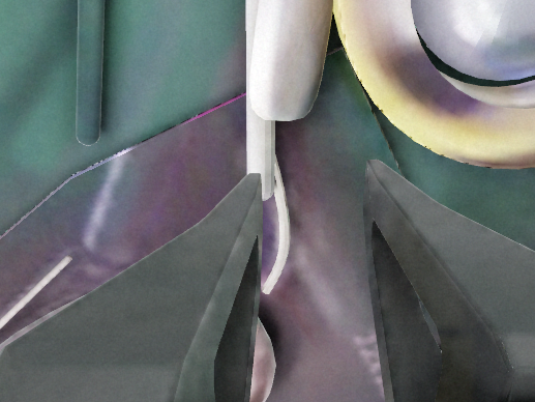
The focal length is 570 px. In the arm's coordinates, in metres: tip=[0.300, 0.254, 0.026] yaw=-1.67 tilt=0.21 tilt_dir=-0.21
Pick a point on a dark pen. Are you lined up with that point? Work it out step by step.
Dark pen: pixel (92, 7)
Where the gripper would land: (306, 129)
Error right in the image: about -0.057 m
Error up in the image: about 0.036 m
Image right, in the arm's axes = (cos(yaw), sin(yaw)) = (cos(-1.67), sin(-1.67)) = (-0.099, -0.995)
Image up, in the arm's axes = (-sin(yaw), cos(yaw)) = (0.995, -0.099)
Move = error right * image right + error up * image up = -0.057 * (-0.099, -0.995) + 0.036 * (0.995, -0.099) = (0.041, 0.053) m
New position = tip + move = (0.300, 0.254) + (0.041, 0.053) = (0.341, 0.307) m
Length of the move = sqrt(0.041^2 + 0.053^2) = 0.067 m
Lined up (within 0.02 m)? 0.067 >= 0.02, so no
